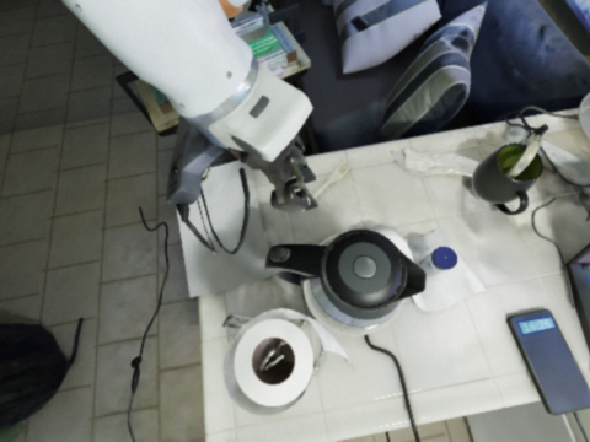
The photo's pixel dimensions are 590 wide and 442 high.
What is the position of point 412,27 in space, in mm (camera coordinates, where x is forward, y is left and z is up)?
(1252, -495, 812)

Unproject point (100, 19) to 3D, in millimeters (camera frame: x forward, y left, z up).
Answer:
(192, 122, 127)

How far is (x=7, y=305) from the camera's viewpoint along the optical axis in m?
1.591

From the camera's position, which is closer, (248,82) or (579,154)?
(248,82)

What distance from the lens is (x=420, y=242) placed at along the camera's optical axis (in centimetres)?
61.6

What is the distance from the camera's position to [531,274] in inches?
22.83

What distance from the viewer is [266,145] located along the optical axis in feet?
0.819

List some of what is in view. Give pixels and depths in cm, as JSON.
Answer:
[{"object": "black mug", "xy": [497, 181], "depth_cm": 55.6}, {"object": "glass electric kettle", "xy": [342, 289], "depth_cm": 35.9}, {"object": "striped pillow", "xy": [440, 68], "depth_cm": 93.2}, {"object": "white paper towel roll", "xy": [237, 368], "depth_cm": 29.6}, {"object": "smartphone", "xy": [529, 328], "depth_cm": 53.3}]

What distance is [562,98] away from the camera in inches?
37.36

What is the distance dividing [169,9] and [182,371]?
1551mm

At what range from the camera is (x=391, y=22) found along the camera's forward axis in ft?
4.155

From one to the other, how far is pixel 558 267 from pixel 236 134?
675mm

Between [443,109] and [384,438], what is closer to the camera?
[443,109]

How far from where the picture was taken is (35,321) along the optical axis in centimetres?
155.3

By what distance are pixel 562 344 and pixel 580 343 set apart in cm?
4.8

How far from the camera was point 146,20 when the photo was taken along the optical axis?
0.194m

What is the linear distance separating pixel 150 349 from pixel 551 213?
162.2 cm

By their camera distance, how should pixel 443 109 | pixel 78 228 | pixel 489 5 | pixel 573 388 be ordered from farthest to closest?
pixel 78 228 → pixel 489 5 → pixel 443 109 → pixel 573 388
